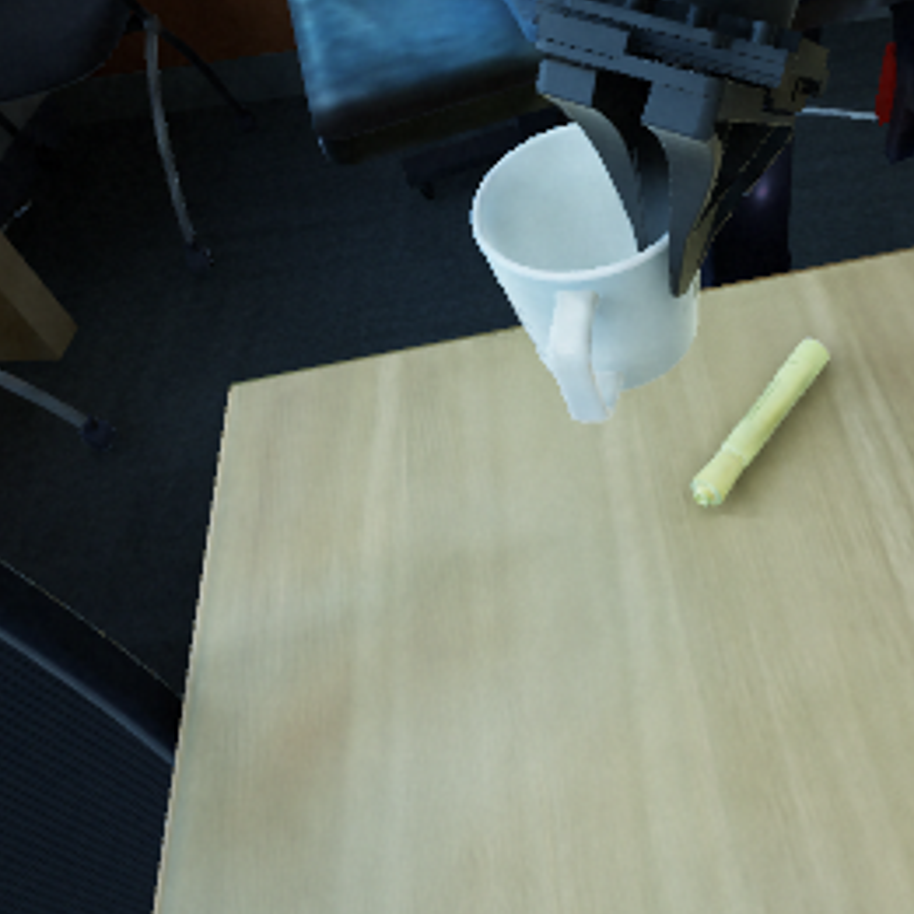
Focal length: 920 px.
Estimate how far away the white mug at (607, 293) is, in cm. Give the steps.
Physical span ~ 11.8 cm
Edge pixels: (525, 141), (654, 378)
Apparent span = sqrt((654 - 525)**2 + (378 - 141)**2) = 270 px
Distance = focal length * physical span / apparent span = 920 * 11.8 / 270 = 40.2 cm
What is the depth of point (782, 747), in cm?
40.1
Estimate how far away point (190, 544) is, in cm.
143.8
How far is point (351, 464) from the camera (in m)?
0.533
